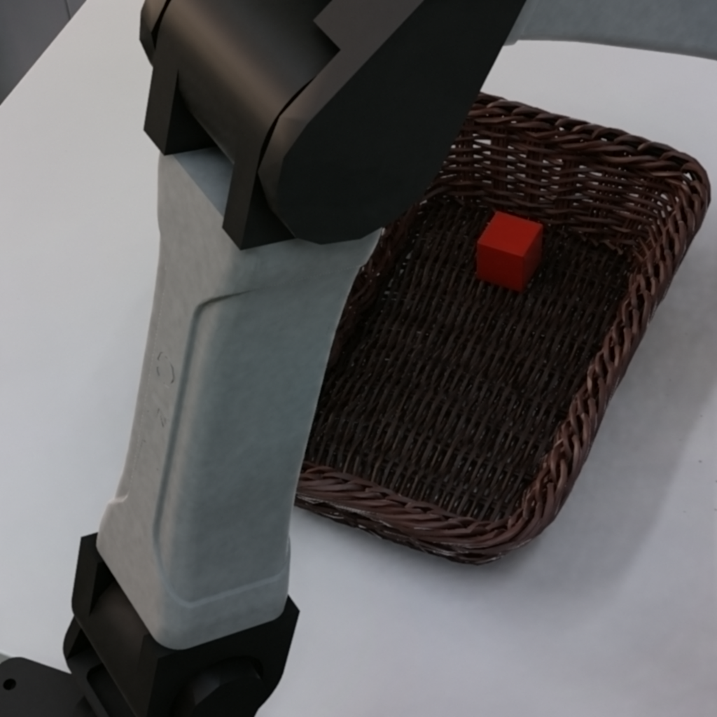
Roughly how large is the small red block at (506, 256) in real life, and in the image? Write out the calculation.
Physical size ≈ 4.0 cm
Opposite edges: (498, 285), (519, 217)
Size in the image = √((519 - 498)² + (285 - 217)²) = 71 px
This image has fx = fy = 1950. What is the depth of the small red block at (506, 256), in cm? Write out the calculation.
Distance = focal length × physical size / size in the image = 1950 × 4.0 / 71 = 109.9 cm
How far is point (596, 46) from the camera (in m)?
1.28
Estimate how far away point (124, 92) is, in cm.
127.1
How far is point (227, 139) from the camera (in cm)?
59.3
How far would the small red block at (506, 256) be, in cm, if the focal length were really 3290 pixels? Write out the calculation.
Distance = focal length × physical size / size in the image = 3290 × 4.0 / 71 = 185.4 cm
